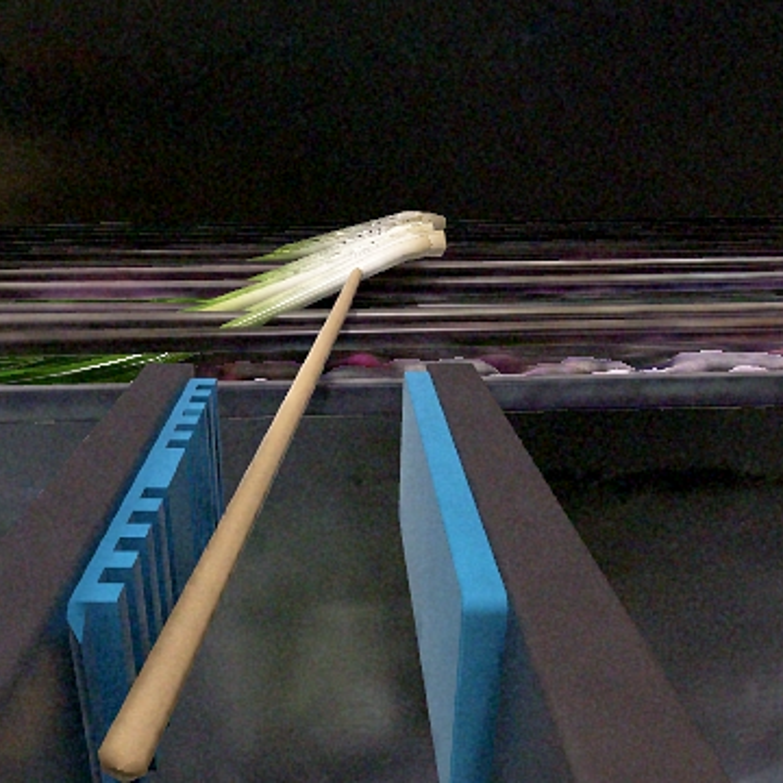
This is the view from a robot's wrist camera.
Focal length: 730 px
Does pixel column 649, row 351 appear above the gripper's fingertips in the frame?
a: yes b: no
a
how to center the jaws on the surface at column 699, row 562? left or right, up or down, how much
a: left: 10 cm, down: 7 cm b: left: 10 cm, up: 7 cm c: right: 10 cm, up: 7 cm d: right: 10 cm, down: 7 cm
d
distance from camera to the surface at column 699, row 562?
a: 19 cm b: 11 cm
a
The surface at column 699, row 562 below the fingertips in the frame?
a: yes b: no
a
